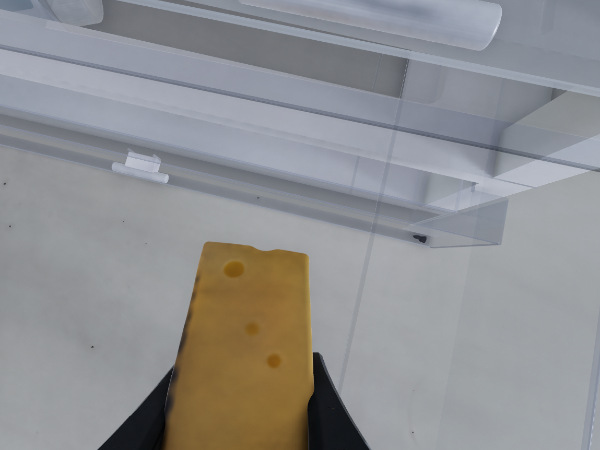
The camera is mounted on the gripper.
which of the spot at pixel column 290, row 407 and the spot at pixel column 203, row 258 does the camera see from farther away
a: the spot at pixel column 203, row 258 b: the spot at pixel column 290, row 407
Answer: a: the spot at pixel column 203, row 258
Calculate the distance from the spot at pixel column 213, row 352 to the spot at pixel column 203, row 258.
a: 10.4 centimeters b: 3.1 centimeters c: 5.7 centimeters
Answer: b: 3.1 centimeters
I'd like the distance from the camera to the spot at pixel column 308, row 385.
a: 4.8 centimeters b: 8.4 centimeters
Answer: b: 8.4 centimeters
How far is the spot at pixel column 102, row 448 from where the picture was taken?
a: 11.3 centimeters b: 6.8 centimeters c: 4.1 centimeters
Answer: b: 6.8 centimeters
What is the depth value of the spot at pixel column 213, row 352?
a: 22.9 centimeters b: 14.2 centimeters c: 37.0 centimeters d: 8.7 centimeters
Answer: d: 8.7 centimeters
